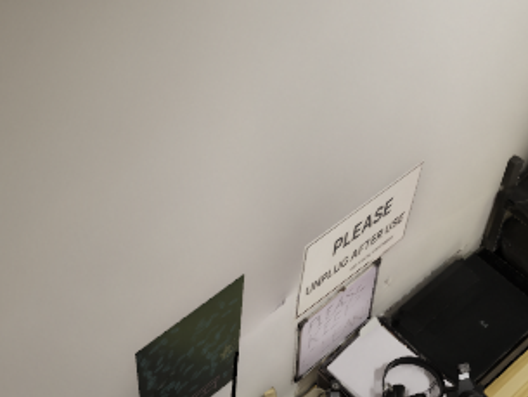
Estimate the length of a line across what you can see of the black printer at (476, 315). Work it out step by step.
True size ≈ 36.1 cm
Opposite edges: (436, 275), (519, 358)
Size in pixels = sqrt((519 - 436)^2 + (358 - 275)^2) = 117 px
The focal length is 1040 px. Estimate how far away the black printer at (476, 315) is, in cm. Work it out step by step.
Depth = focal length * true size / size in pixels = 1040 * 36.1 / 117 = 320.9 cm
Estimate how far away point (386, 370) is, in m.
2.877
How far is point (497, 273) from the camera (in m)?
3.144
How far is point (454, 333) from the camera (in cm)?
302.0
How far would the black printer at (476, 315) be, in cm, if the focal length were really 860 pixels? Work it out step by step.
Depth = focal length * true size / size in pixels = 860 * 36.1 / 117 = 265.4 cm
